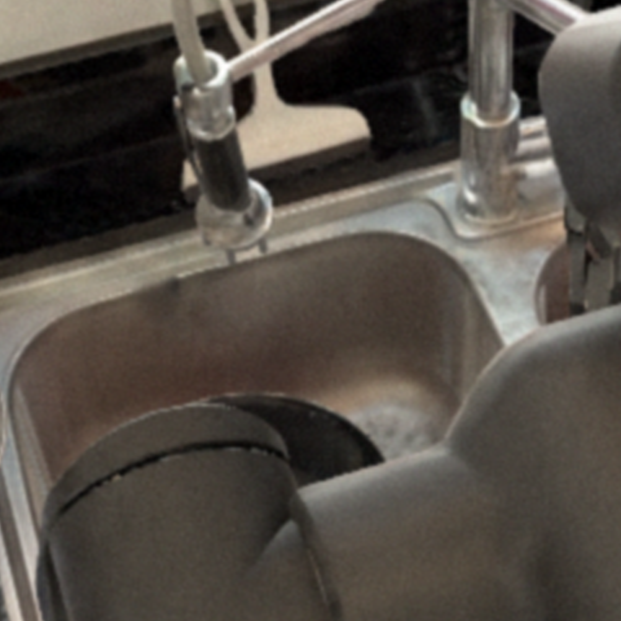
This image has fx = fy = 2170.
The depth of the surface at (275, 128) is 5.0 ft.
Judging by eye, the chrome spring tap @ (542, 1) is 4.4 ft from the camera.
The depth of the stainless steel double sink @ (316, 208) is 5.1 ft.
The surface at (34, 205) appears at a camera distance of 5.1 ft.
Of the surface at (151, 260) and the surface at (316, 586), the more remote from the camera is the surface at (151, 260).
The depth of the surface at (477, 386) is 2.4 ft.
The surface at (231, 521) appears at a camera distance of 2.3 ft.
From the viewpoint of this photo, the surface at (451, 1) is 5.1 ft away.
